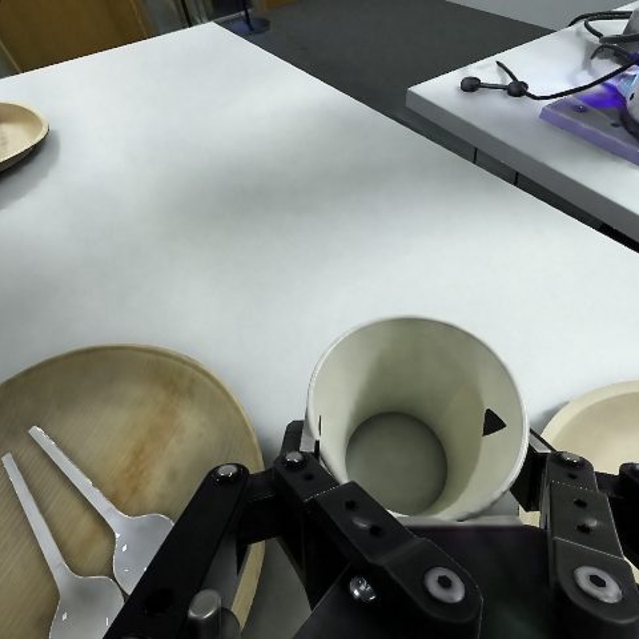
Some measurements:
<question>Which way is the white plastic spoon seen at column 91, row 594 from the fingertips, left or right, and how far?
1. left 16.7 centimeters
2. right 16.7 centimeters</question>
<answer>1</answer>
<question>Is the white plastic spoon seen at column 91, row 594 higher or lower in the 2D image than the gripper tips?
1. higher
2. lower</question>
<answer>2</answer>
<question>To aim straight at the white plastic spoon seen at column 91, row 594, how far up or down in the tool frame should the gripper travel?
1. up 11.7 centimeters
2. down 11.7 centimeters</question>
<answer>2</answer>
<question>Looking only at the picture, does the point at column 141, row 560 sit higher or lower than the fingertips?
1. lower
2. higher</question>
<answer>1</answer>
